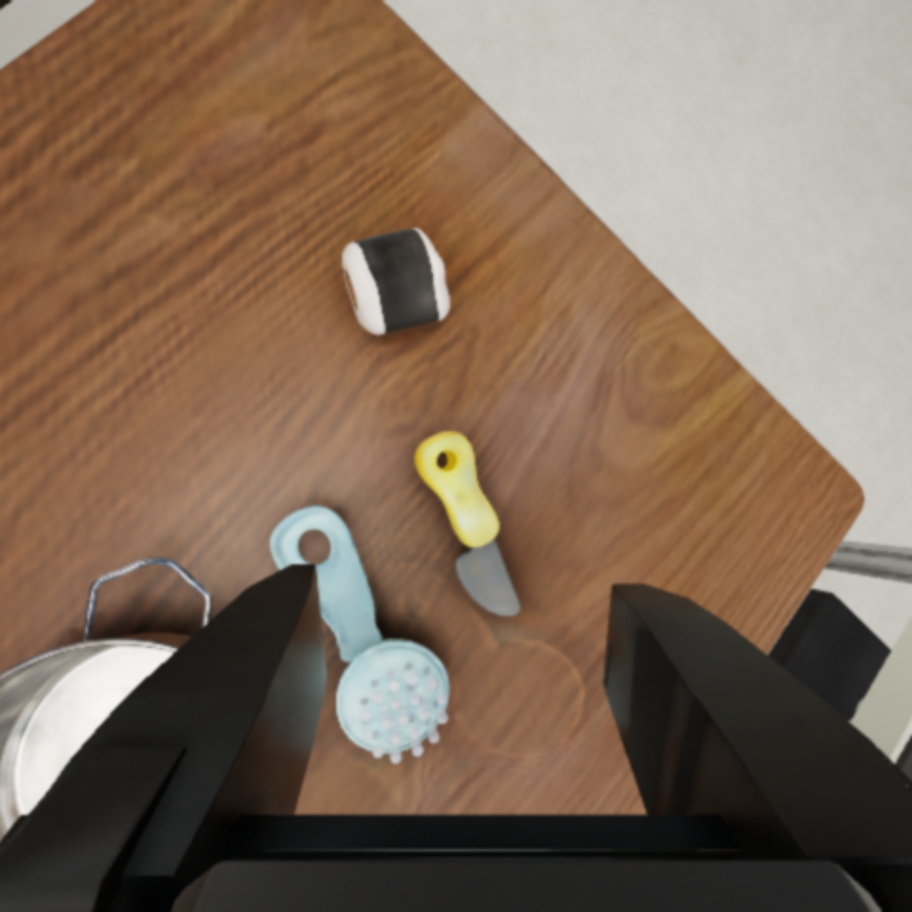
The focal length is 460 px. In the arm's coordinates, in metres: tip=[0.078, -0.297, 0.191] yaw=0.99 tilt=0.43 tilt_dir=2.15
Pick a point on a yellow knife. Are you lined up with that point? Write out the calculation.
Yellow knife: at (477, 576)
Where the gripper would land: (410, 552)
Error right in the image ≈ 0.026 m
Error up in the image ≈ -0.009 m
Image right, in the arm's axes = (cos(yaw), sin(yaw)) = (cos(0.99), sin(0.99)) = (0.549, 0.836)
Image up, in the arm's axes = (-sin(yaw), cos(yaw)) = (-0.836, 0.549)
Move = error right × image right + error up × image up = 0.026 × (0.549, 0.836) + (-0.009) × (-0.836, 0.549) = (0.022, 0.017) m
Target = tip + move = (0.078, -0.297) + (0.022, 0.017) = (0.100, -0.280) m
Length of the move = √(0.022² + 0.017²) = 0.028 m
Lined up (within 0.02 m)? 0.028 ≥ 0.02, so no
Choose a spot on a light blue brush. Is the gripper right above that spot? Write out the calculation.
Light blue brush: at (369, 700)
Where the gripper would land: (410, 552)
Error right in the image ≈ -0.016 m
Error up in the image ≈ -0.050 m
Image right, in the arm's axes = (cos(yaw), sin(yaw)) = (cos(0.99), sin(0.99)) = (0.549, 0.836)
Image up, in the arm's axes = (-sin(yaw), cos(yaw)) = (-0.836, 0.549)
Move = error right × image right + error up × image up = -0.016 × (0.549, 0.836) + (-0.050) × (-0.836, 0.549) = (0.033, -0.041) m
Target = tip + move = (0.078, -0.297) + (0.033, -0.041) = (0.111, -0.338) m
Length of the move = √(0.033² + (-0.041)²) = 0.053 m
Lined up (within 0.02 m)? 0.053 ≥ 0.02, so no
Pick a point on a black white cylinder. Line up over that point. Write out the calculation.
Black white cylinder: at (396, 289)
Where the gripper would land: (410, 552)
Error right in the image ≈ -0.009 m
Error up in the image ≈ 0.096 m
Image right, in the arm's axes = (cos(yaw), sin(yaw)) = (cos(0.99), sin(0.99)) = (0.549, 0.836)
Image up, in the arm's axes = (-sin(yaw), cos(yaw)) = (-0.836, 0.549)
Move = error right × image right + error up × image up = -0.009 × (0.549, 0.836) + 0.096 × (-0.836, 0.549) = (-0.085, 0.045) m
Target = tip + move = (0.078, -0.297) + (-0.085, 0.045) = (-0.007, -0.252) m
Length of the move = √((-0.085)² + 0.045²) = 0.096 m
Lined up to begin with (within 0.02 m)? 0.096 ≥ 0.02, so no
